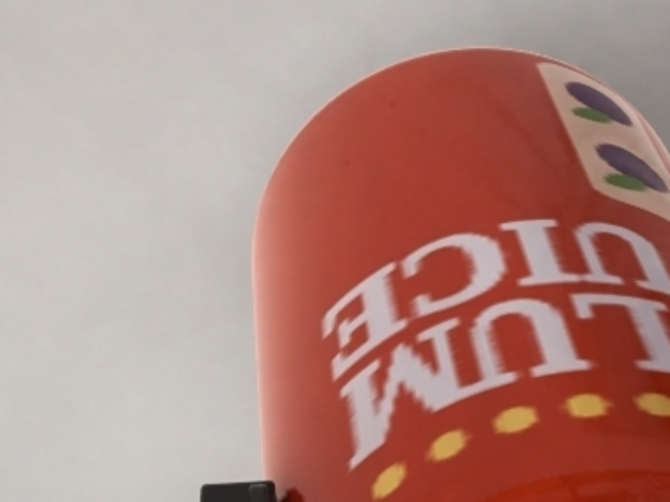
So how far away from us is the spot at pixel <222, 29> in this picture?
10.6 inches

How far away does the spot at pixel <209, 63> sit from the point where this was shot?
10.7 inches

distance from camera to the spot at pixel <224, 268>?
11.4 inches

Assess if the spot at pixel <644, 195> is at a larger distance from the camera than the spot at pixel <16, 490>.
no

Quick one: depth of the spot at pixel <647, 113>?
11.0 inches

Estimate the camera's range to the spot at pixel <218, 283>.
11.4 inches

